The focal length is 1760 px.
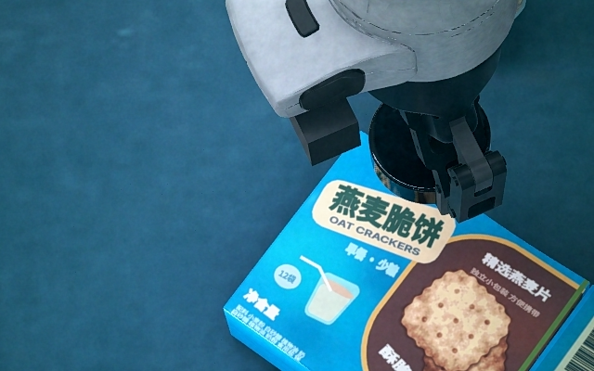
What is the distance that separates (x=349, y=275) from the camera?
1.009m

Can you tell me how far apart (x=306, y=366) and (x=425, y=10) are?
0.307 meters

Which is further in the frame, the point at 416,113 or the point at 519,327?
the point at 519,327

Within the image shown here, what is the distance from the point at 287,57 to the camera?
781 millimetres

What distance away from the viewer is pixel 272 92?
781 millimetres

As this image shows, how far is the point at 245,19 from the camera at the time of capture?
2.605 feet

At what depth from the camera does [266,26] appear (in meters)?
0.789

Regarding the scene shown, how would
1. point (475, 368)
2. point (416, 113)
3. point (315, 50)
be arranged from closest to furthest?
point (315, 50), point (416, 113), point (475, 368)

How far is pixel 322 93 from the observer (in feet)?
2.574

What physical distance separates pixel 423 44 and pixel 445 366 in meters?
0.274

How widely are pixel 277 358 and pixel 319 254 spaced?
0.216ft

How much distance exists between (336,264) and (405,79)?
243mm

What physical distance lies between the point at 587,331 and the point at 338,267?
0.146 metres

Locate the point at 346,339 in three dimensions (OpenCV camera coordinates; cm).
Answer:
(2.8, 8.7, 99.5)

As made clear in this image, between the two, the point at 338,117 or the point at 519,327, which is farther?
the point at 519,327

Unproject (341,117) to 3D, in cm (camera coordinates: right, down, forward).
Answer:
(2.0, -3.1, 79.6)

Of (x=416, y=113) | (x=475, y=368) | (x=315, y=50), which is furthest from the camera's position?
(x=475, y=368)

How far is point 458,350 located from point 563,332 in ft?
0.195

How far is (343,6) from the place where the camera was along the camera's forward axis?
0.766 m

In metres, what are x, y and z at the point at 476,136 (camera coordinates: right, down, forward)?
(0.091, -0.025, 0.893)

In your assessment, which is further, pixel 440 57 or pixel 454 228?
pixel 454 228

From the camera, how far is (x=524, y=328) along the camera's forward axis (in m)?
0.989

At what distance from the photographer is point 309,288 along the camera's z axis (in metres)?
1.008
